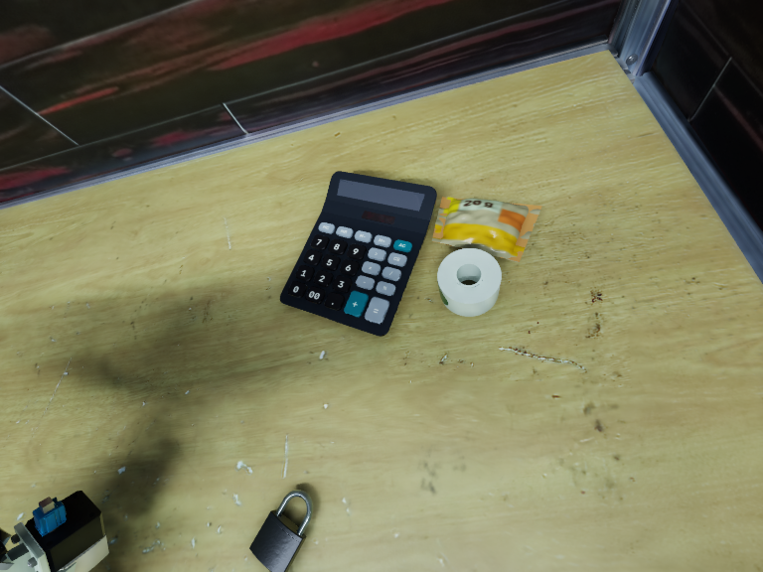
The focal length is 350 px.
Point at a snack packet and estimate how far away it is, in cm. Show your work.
Location: (482, 219)
Edges: (438, 211), (530, 234)
Apparent span = sqrt((530 - 438)^2 + (234 - 211)^2) = 95 px
Real span ≈ 9.1 cm
Distance from the camera = focal length * real span / apparent span = 350 * 9.1 / 95 = 33.5 cm
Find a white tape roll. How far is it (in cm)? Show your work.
Location: (462, 269)
Edges: (469, 248), (469, 316)
Apparent span = 316 - 248 = 68 px
Real span ≈ 5.9 cm
Distance from the camera = focal length * real span / apparent span = 350 * 5.9 / 68 = 30.4 cm
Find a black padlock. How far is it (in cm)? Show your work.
Location: (282, 538)
Edges: (266, 519), (304, 541)
Apparent span = sqrt((304 - 266)^2 + (541 - 519)^2) = 44 px
Real span ≈ 3.3 cm
Distance from the camera = focal length * real span / apparent span = 350 * 3.3 / 44 = 26.2 cm
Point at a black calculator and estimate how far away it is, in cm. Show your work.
Location: (366, 241)
Edges: (331, 319), (388, 178)
Apparent span = sqrt((388 - 331)^2 + (319 - 178)^2) = 152 px
Real span ≈ 15.2 cm
Distance from the camera = focal length * real span / apparent span = 350 * 15.2 / 152 = 35.0 cm
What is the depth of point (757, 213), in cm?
32.9
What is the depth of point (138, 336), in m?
0.38
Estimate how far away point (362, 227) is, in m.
0.36
